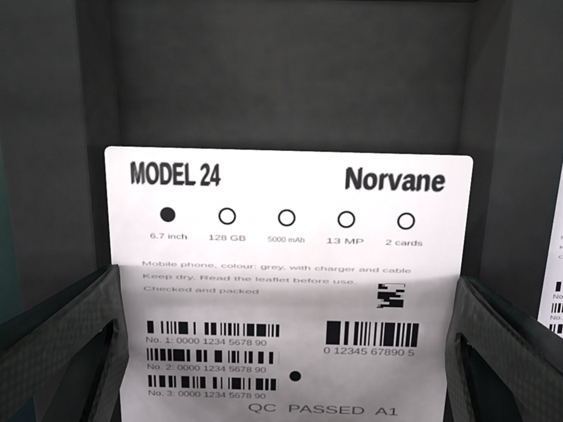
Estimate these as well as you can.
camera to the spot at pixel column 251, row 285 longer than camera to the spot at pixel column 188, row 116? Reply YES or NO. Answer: NO
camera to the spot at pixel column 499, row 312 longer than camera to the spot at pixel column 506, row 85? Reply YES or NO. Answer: NO
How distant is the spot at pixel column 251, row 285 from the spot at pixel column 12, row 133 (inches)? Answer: approximately 2.7 in
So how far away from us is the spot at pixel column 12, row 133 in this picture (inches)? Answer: approximately 4.2 in
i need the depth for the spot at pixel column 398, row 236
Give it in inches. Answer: approximately 3.8 in
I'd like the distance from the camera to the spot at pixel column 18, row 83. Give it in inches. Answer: approximately 4.1 in
